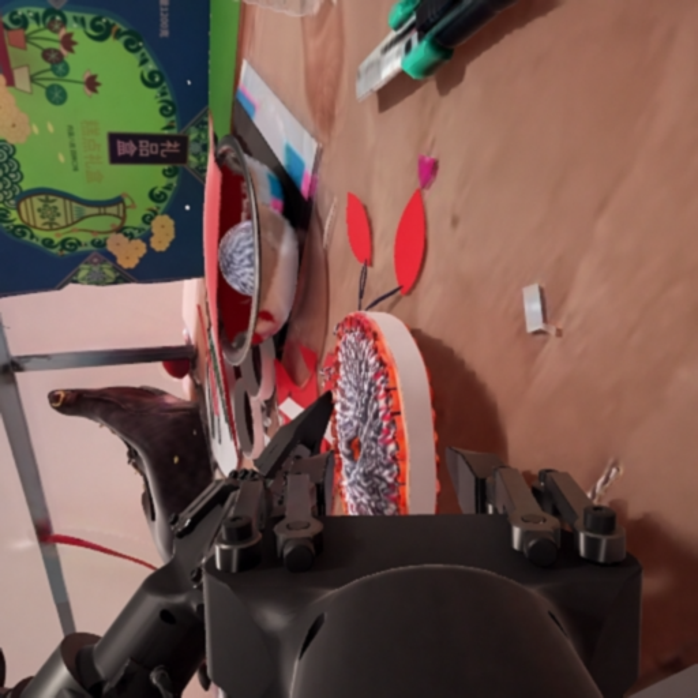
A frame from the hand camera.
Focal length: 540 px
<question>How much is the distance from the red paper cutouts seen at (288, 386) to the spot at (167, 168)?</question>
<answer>Roughly 0.346 metres</answer>
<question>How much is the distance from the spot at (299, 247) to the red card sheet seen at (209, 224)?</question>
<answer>Roughly 0.093 metres</answer>
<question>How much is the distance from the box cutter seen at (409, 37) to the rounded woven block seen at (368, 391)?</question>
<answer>Roughly 0.153 metres</answer>
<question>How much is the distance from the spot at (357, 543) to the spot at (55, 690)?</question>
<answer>Roughly 0.213 metres</answer>
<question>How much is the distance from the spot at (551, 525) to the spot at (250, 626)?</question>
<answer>Roughly 0.065 metres</answer>
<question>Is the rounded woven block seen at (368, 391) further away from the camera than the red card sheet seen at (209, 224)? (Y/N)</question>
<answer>N</answer>
